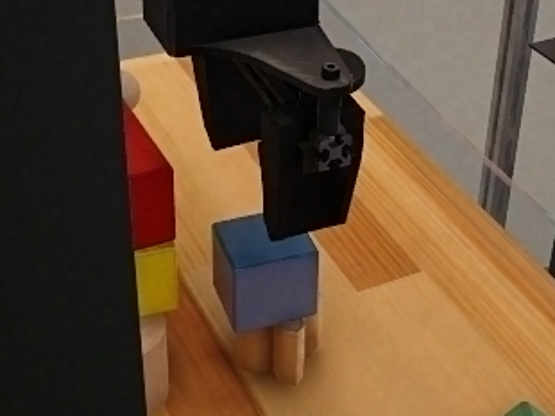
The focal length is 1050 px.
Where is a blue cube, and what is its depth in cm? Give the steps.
Pixel: (258, 268)
Endpoints: (254, 215), (278, 324)
Apparent size = √((278 - 254)² + (324 - 215)²) = 112 px
Physical size ≈ 3.9 cm
Depth = focal length × physical size / apparent size = 1050 × 3.9 / 112 = 36.6 cm
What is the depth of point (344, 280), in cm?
43.6
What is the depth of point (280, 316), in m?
0.372
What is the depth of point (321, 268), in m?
0.442
